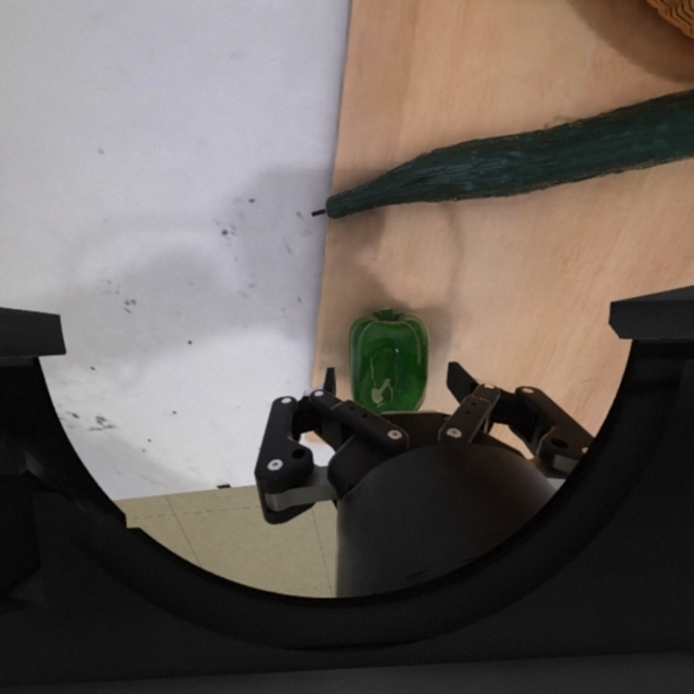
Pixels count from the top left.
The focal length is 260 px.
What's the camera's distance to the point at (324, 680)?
Around 1.1 centimetres.
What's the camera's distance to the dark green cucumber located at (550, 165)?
Around 16.5 centimetres.
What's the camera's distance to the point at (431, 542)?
Around 5.4 centimetres.
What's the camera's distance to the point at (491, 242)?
Around 21.3 centimetres.
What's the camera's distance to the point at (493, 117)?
Around 18.4 centimetres.
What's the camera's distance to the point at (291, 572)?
Around 127.2 centimetres.
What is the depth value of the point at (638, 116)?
15.5 centimetres, roughly.
